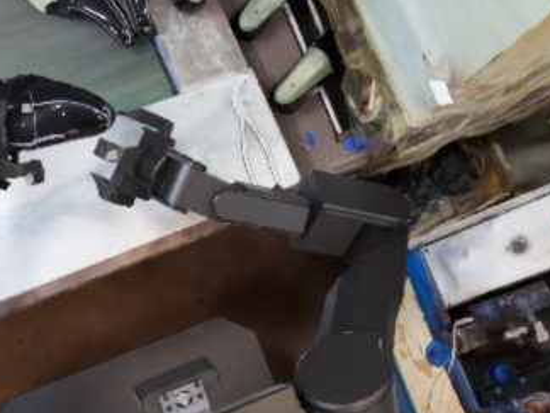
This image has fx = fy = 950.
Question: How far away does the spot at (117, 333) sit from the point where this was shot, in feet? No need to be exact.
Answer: Approximately 7 feet.

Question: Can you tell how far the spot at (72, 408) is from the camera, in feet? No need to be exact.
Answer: Looks like 7 feet.

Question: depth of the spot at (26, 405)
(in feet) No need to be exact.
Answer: Estimated at 6 feet.

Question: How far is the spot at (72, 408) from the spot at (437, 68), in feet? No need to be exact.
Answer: I get 4 feet.

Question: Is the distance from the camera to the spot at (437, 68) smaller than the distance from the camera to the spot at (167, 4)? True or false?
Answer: true

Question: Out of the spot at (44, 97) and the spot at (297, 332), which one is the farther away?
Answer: The spot at (297, 332) sits farther back.

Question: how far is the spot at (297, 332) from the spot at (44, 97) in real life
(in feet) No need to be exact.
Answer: Close to 4 feet.

